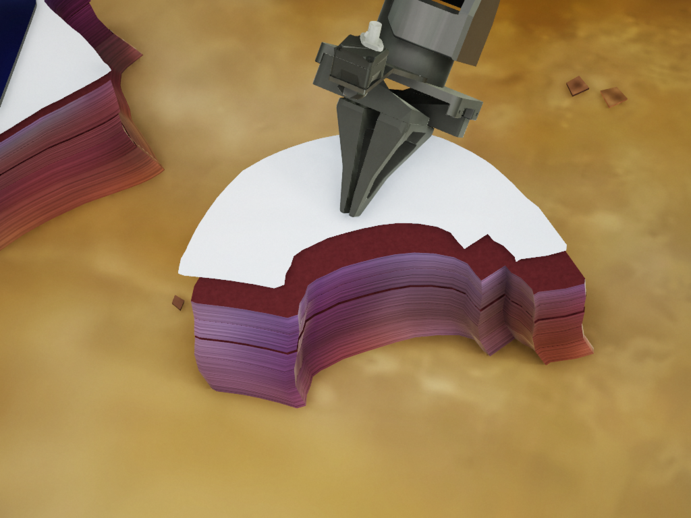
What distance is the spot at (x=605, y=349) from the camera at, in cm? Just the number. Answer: 99.7
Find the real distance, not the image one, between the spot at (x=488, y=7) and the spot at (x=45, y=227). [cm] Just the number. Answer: 38.9
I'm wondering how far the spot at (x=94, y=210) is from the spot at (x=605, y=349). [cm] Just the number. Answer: 40.1
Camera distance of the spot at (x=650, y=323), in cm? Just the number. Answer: 100.8
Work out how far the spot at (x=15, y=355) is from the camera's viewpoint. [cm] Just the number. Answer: 100.1
